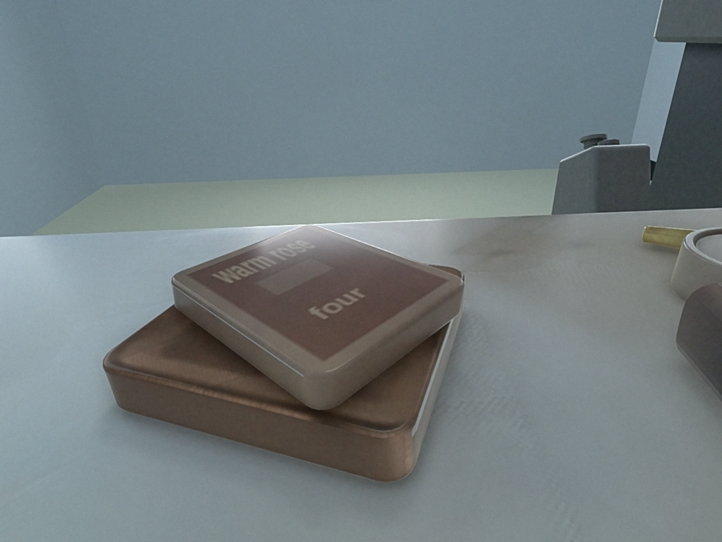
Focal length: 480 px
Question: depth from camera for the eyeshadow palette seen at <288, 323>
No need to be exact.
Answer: Roughly 12 cm.

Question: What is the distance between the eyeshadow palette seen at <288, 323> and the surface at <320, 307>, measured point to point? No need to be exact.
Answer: Roughly 1 cm.

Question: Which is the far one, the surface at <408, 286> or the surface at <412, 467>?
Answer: The surface at <408, 286>.

